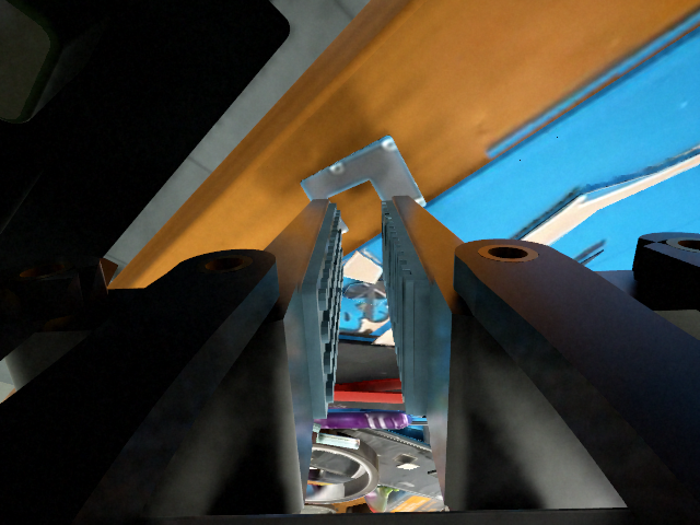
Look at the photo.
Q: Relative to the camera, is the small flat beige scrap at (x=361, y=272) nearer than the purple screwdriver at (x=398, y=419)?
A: yes
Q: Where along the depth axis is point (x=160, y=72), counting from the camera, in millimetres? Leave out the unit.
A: 672
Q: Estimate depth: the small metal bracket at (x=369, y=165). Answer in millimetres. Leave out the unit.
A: 112
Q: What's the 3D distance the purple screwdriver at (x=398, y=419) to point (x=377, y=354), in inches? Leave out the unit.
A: 2.7
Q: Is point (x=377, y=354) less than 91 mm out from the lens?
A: no
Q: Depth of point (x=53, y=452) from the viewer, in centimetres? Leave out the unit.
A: 1.9
